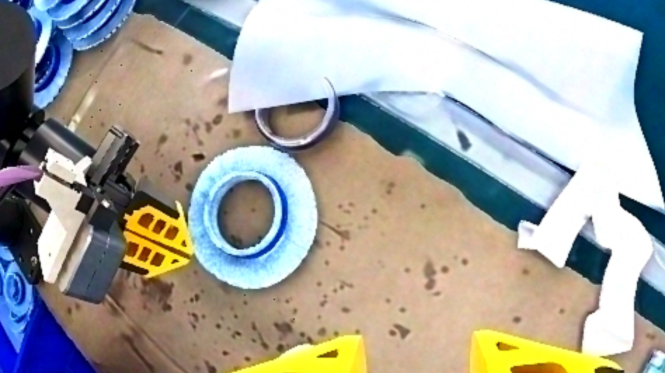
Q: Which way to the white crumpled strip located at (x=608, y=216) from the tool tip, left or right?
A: right
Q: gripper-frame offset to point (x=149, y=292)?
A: left 26.0 cm, then down 15.7 cm, then forward 18.6 cm
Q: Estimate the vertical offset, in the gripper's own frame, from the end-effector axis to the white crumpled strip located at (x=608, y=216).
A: down 7.0 cm
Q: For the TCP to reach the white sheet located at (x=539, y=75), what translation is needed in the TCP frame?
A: right 13.0 cm, then up 4.0 cm, then forward 29.7 cm
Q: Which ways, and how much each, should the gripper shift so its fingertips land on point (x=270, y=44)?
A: left 13.7 cm, then up 6.6 cm, then forward 30.9 cm
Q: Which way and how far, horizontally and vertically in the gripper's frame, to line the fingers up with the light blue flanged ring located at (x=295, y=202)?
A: left 9.8 cm, then down 7.1 cm
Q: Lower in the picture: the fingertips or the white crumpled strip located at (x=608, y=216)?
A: the fingertips
